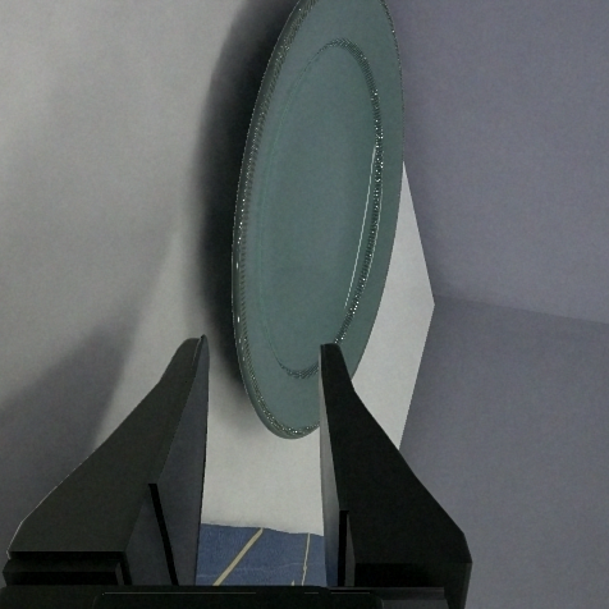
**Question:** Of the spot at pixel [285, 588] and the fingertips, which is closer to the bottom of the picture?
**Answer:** the spot at pixel [285, 588]

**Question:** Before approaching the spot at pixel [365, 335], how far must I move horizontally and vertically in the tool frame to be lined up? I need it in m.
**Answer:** right 0.052 m and down 0.096 m

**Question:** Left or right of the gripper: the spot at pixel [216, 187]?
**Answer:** left

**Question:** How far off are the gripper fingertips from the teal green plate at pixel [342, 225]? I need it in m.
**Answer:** 0.189 m

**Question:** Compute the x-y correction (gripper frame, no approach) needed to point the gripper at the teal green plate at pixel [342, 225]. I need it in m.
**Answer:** right 0.036 m and down 0.025 m

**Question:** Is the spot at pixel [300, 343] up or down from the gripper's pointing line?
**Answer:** down

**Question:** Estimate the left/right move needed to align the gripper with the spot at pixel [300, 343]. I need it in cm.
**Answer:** right 1.1 cm

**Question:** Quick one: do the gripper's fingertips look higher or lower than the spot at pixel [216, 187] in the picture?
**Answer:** lower

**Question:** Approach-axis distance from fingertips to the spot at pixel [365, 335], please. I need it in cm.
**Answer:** 17.9 cm

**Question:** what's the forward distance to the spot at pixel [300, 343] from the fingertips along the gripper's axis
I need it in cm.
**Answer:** 12.0 cm

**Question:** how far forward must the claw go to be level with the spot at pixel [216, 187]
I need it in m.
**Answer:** 0.070 m

